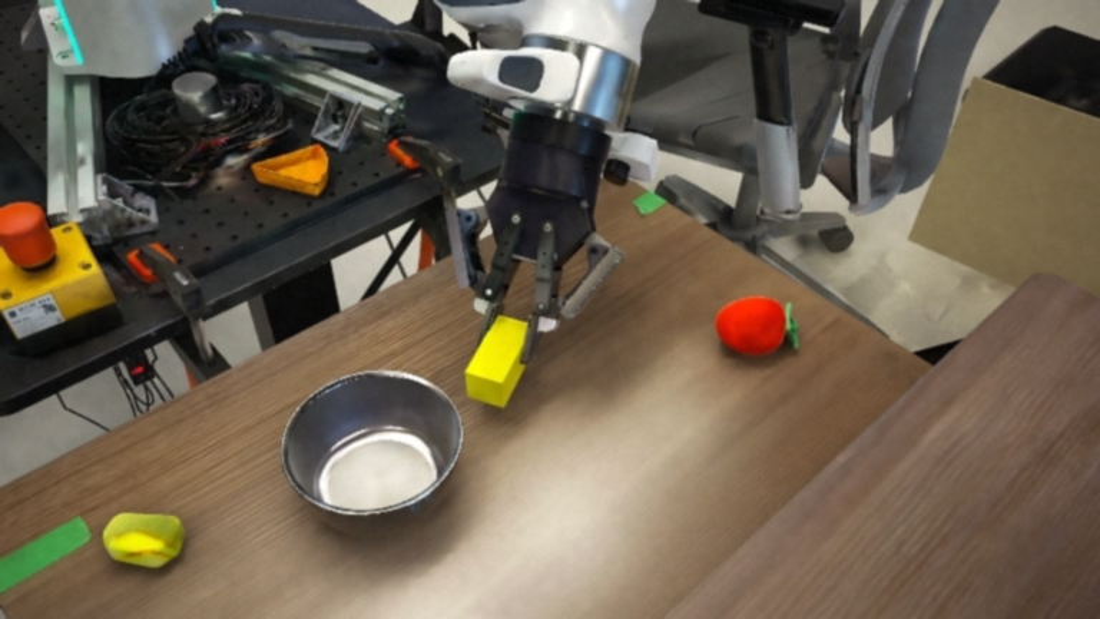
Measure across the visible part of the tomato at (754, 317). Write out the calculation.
Actual span: about 4.8 cm
Opposite edges: (750, 297), (762, 355)
Span in pixels = sqrt((762 - 750)^2 + (355 - 297)^2) = 59 px
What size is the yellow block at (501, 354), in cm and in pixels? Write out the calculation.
Actual span: about 6.6 cm
Opposite edges: (479, 399), (519, 321)
Span in pixels = sqrt((519 - 479)^2 + (399 - 321)^2) = 88 px
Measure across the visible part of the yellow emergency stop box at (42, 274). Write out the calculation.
Actual span: about 11.1 cm
Opposite edges: (15, 203), (67, 339)
Span in pixels = sqrt((67 - 15)^2 + (339 - 203)^2) = 146 px
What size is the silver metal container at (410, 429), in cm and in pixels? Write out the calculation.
Actual span: about 11.9 cm
Opposite edges: (313, 510), (437, 387)
Span in pixels = sqrt((437 - 313)^2 + (510 - 387)^2) = 175 px
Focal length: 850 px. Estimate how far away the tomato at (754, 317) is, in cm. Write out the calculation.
Depth = focal length * actual span / span in pixels = 850 * 4.8 / 59 = 69.2 cm
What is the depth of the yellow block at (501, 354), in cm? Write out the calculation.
Depth = focal length * actual span / span in pixels = 850 * 6.6 / 88 = 63.8 cm
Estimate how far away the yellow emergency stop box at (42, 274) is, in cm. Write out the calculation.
Depth = focal length * actual span / span in pixels = 850 * 11.1 / 146 = 64.6 cm
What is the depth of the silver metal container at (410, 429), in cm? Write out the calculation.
Depth = focal length * actual span / span in pixels = 850 * 11.9 / 175 = 57.8 cm
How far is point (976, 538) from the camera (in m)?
0.43
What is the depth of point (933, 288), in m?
1.84
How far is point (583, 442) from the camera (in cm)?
62.6
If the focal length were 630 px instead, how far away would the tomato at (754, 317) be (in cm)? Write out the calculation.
Depth = focal length * actual span / span in pixels = 630 * 4.8 / 59 = 51.3 cm
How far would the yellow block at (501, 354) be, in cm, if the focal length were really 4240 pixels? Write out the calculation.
Depth = focal length * actual span / span in pixels = 4240 * 6.6 / 88 = 318.0 cm
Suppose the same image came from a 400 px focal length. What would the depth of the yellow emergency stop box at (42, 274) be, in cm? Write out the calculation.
Depth = focal length * actual span / span in pixels = 400 * 11.1 / 146 = 30.4 cm
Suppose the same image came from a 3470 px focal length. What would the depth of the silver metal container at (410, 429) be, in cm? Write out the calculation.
Depth = focal length * actual span / span in pixels = 3470 * 11.9 / 175 = 236.0 cm
